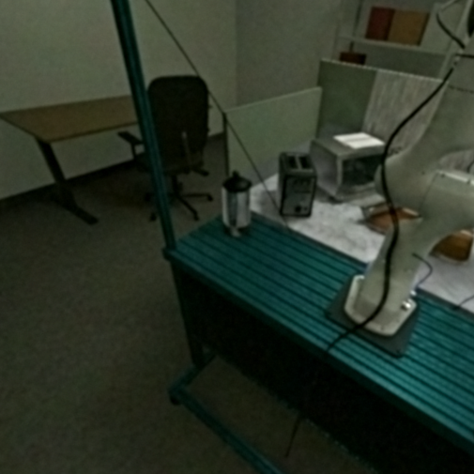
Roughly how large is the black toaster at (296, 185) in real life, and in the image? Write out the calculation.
Physical size ≈ 27.1 cm
Edge pixels: (294, 216), (299, 153)
Size in the image = sqrt((299 - 294)^2 + (216 - 153)^2) = 63 px
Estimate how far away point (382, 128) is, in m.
1.413
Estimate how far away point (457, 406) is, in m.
0.625
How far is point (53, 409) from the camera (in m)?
1.297
